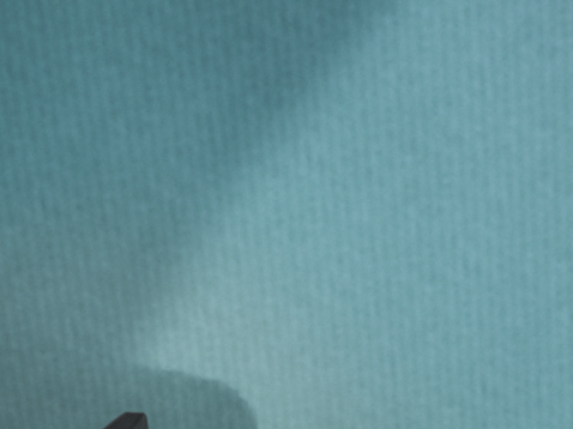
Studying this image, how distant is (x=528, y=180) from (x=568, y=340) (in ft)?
0.152

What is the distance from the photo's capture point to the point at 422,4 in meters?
0.196

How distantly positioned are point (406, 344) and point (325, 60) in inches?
3.14

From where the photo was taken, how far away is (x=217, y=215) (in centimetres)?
20.8

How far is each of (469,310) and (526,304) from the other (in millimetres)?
16

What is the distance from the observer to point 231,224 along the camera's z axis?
0.683ft

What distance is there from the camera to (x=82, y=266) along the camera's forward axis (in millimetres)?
213

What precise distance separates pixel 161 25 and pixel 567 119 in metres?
0.108

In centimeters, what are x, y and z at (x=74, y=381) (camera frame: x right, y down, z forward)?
(-5.9, 4.7, 21.9)

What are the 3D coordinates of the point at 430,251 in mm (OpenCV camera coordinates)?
(39, 10, 205)

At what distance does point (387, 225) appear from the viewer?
205 millimetres

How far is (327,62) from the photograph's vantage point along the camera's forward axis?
200mm

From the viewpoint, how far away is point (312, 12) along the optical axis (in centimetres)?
19.8

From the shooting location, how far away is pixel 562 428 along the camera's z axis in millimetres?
210

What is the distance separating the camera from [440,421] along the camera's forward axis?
212 millimetres

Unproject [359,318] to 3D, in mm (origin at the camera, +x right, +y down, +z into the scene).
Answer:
(20, 28, 209)

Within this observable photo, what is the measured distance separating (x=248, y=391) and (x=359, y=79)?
91mm

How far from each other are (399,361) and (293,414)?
34 mm
